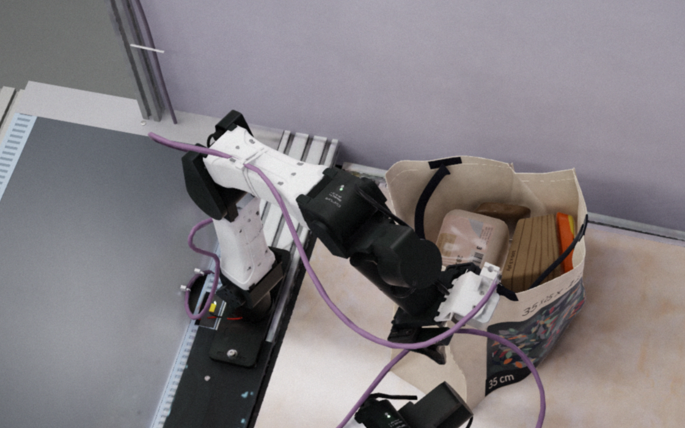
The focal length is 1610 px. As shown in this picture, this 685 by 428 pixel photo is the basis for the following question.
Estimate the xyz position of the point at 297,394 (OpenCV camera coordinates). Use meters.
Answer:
(-0.065, 0.261, 2.333)

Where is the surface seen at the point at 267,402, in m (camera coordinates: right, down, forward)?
(-0.108, 0.272, 2.330)

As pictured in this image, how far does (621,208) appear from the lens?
2.495m

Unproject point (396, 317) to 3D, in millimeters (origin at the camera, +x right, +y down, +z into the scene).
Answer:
(66, 126, 1962)

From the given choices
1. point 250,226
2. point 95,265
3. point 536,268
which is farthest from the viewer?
point 95,265

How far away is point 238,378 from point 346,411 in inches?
6.56

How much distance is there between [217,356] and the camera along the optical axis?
2.353 metres

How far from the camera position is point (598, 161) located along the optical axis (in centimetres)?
239.6

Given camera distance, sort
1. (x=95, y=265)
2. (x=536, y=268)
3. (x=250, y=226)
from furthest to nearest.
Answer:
1. (x=95, y=265)
2. (x=536, y=268)
3. (x=250, y=226)

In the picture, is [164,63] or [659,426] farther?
[164,63]

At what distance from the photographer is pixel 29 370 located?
237.8 cm

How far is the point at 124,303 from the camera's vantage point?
95.44 inches

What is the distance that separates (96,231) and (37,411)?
1.005ft

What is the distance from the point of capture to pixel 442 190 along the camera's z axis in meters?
2.341

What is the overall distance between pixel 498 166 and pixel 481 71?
140mm

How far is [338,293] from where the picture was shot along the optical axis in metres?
2.411

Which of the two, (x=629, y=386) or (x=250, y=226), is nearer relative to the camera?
(x=250, y=226)

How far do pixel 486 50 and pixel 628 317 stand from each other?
45.4 centimetres

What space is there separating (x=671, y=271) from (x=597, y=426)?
27.6 cm

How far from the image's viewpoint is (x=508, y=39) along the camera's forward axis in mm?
2194

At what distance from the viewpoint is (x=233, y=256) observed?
2.199 meters

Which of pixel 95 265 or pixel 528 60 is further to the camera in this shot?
pixel 95 265

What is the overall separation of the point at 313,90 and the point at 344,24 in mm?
196
